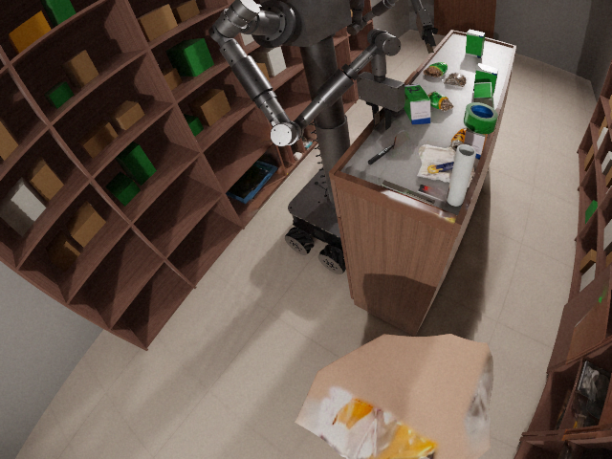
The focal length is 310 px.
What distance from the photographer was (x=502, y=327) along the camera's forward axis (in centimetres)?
141.5

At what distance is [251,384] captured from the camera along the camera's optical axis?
1.53 metres

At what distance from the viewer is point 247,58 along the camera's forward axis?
0.72 meters

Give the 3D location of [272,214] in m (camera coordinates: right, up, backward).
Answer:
(-0.248, 0.108, -2.226)

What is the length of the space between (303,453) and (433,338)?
1.01m

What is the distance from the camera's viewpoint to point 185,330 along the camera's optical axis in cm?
179.4

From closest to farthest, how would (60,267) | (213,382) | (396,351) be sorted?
(396,351) → (60,267) → (213,382)

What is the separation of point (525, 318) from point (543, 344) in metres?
0.20

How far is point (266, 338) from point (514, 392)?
1.43 metres

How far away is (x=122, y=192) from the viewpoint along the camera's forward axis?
1439 mm

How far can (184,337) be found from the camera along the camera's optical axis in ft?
5.80

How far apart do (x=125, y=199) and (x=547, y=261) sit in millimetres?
2581

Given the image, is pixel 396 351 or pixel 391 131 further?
pixel 391 131

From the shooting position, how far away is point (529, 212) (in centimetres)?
179.0

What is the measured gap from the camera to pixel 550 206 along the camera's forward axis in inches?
69.96

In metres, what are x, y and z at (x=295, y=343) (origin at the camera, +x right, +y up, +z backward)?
(-0.056, -0.638, -1.630)

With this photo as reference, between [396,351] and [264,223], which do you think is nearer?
[396,351]
